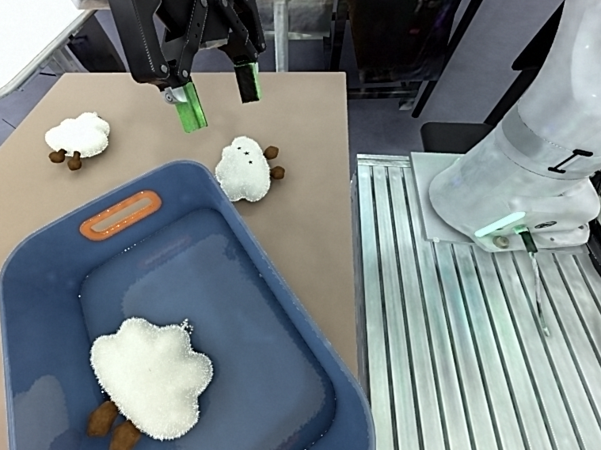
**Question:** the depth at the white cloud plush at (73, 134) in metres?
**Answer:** approximately 0.318 m

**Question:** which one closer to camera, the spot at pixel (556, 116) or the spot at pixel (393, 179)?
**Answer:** the spot at pixel (556, 116)

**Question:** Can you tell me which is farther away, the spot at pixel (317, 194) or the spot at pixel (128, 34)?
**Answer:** the spot at pixel (317, 194)

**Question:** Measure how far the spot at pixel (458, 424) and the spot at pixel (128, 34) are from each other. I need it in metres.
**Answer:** approximately 0.537 m

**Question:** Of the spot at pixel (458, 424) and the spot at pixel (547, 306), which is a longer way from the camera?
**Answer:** the spot at pixel (547, 306)

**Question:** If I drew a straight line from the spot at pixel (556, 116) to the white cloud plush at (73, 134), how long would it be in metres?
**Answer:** approximately 0.606 m

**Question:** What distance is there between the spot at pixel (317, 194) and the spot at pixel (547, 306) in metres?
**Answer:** approximately 0.386 m

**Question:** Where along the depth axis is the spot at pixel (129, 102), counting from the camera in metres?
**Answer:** approximately 0.407 m

